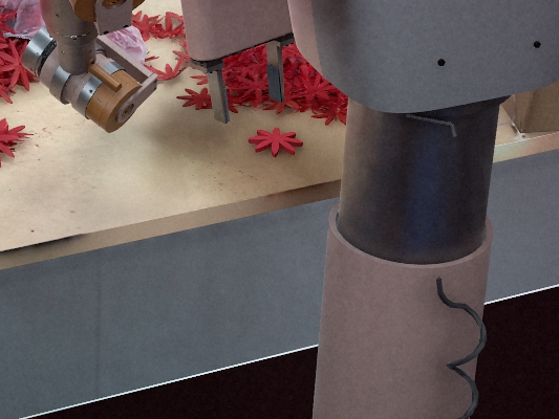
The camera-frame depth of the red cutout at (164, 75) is 2.76 m.
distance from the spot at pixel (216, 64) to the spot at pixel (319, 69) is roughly 0.38 m
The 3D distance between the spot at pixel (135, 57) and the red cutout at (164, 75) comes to 0.05 m.
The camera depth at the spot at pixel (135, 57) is 2.73 m.
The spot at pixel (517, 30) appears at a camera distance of 2.12 m.
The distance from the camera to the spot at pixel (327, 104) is 2.70 m.
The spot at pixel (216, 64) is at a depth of 2.53 m.
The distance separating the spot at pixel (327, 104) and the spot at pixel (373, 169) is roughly 0.49 m.
